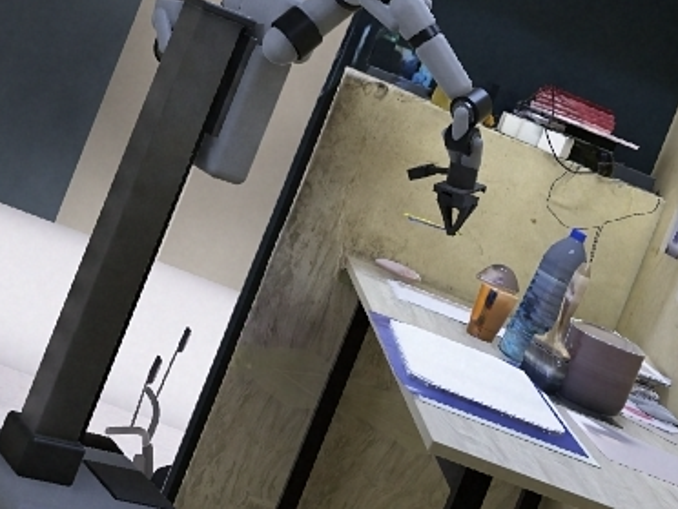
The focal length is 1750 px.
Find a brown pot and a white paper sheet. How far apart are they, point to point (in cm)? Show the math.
Brown pot: pixel (585, 378), depth ~ 308.8 cm
White paper sheet: pixel (454, 358), depth ~ 298.9 cm
Offset across the image ~ 24.1 cm
Depth offset = 308.8 - 298.9 = 9.9 cm
Straight-line distance = sqrt(offset across the image**2 + depth offset**2) = sqrt(24.1**2 + 9.9**2) = 26.1 cm
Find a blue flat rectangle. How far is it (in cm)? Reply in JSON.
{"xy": [565, 444], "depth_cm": 269.0}
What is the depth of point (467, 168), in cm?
331.2
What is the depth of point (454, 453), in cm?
237.8
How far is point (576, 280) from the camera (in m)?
3.167
